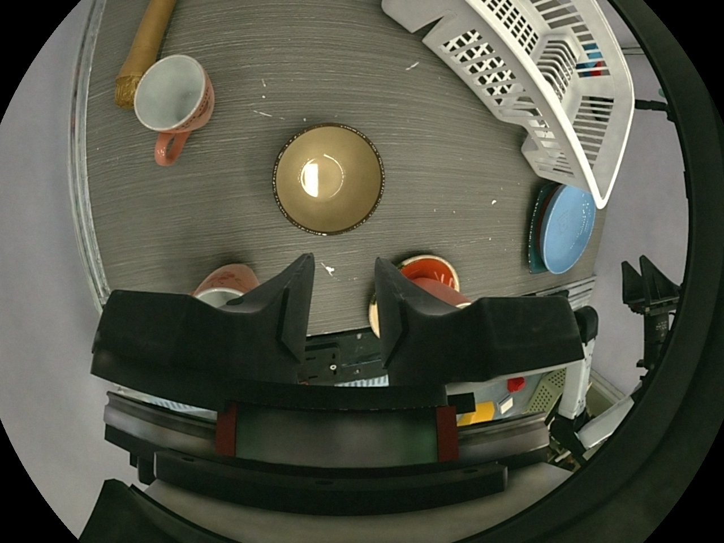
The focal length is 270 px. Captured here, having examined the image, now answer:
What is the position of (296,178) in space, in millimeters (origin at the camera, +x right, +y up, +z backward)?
(-72, 103, -281)

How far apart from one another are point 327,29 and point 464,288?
43.3 cm

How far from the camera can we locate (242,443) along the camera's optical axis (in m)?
0.027

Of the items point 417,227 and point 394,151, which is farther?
point 417,227

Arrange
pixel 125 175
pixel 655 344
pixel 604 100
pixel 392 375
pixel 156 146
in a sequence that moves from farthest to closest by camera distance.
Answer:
pixel 604 100 > pixel 655 344 > pixel 125 175 > pixel 156 146 > pixel 392 375

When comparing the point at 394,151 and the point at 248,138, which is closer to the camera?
the point at 248,138

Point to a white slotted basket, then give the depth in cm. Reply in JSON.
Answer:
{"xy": [561, 113], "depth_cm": 19.4}

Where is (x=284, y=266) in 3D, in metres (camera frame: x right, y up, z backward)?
(-0.096, 0.007, -0.326)

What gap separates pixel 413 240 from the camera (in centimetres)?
36.8

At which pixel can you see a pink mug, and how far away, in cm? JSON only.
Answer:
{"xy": [172, 92], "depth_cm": 18.4}

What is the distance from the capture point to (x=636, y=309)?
302mm

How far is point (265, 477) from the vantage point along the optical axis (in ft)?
0.087

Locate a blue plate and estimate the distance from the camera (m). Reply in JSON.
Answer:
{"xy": [573, 204], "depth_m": 0.412}

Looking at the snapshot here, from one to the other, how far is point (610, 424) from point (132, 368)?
2.286ft

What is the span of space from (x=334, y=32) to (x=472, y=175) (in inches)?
10.78

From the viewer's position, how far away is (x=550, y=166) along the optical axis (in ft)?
1.046

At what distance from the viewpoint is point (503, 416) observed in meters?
0.734

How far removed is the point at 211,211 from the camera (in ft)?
0.895

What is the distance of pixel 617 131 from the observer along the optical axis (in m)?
0.262

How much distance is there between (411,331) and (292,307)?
0.152ft
